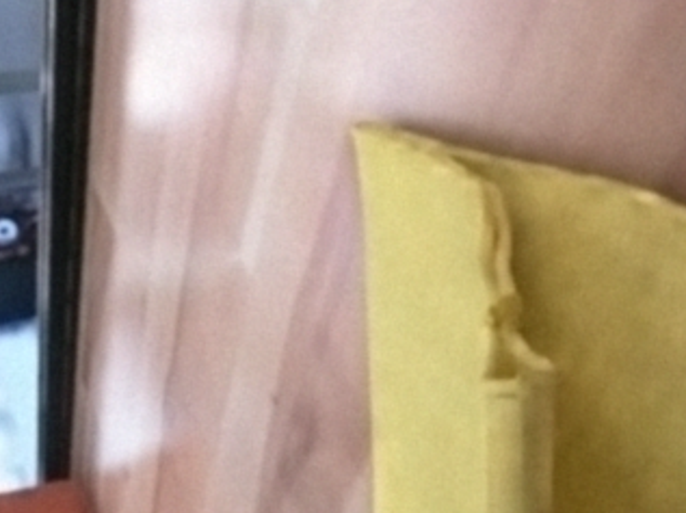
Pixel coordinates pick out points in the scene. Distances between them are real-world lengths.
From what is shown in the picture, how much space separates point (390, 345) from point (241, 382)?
0.149 m

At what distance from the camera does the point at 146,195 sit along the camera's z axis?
1.504 feet

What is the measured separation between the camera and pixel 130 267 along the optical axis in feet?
1.654

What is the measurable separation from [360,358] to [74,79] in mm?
268

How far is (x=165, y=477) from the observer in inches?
20.65

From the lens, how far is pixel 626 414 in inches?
7.41

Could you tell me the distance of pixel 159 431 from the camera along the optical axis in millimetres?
518

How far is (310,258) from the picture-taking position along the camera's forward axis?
316 millimetres

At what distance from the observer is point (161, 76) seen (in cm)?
40.8

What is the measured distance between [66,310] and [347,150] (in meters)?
0.386

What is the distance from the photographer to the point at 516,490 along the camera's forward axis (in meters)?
0.140

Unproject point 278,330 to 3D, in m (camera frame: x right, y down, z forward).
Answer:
(-0.022, 0.026, 0.352)

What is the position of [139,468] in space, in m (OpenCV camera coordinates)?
(-0.113, 0.119, 0.569)

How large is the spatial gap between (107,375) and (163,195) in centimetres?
19.4

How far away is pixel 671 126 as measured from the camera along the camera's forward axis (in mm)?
169

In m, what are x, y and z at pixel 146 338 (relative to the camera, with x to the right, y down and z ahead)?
(-0.098, 0.041, 0.505)
